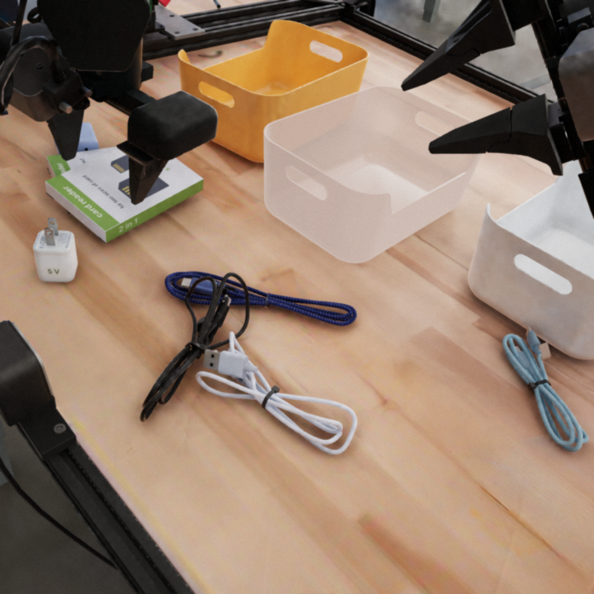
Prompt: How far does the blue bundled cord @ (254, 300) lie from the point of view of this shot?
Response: 20 inches

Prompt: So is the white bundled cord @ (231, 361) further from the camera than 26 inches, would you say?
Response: no

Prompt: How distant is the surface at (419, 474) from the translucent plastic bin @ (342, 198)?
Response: 9 inches

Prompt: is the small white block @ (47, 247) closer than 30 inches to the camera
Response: yes

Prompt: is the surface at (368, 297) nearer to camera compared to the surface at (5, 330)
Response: no

